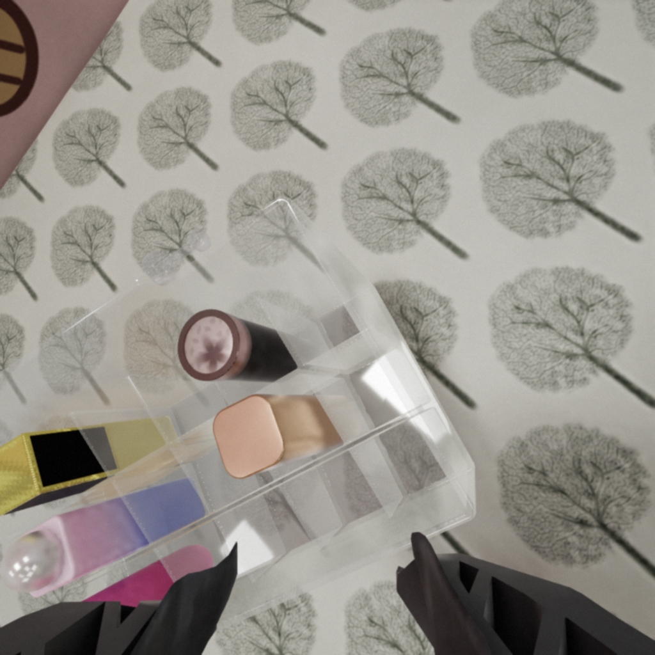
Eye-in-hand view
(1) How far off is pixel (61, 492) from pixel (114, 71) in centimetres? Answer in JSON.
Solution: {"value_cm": 24.6}
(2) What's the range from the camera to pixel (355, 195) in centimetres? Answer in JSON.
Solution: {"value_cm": 20.1}
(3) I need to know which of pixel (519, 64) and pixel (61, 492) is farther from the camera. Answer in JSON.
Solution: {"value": "pixel (519, 64)"}
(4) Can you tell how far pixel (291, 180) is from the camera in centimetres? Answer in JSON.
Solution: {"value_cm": 21.3}
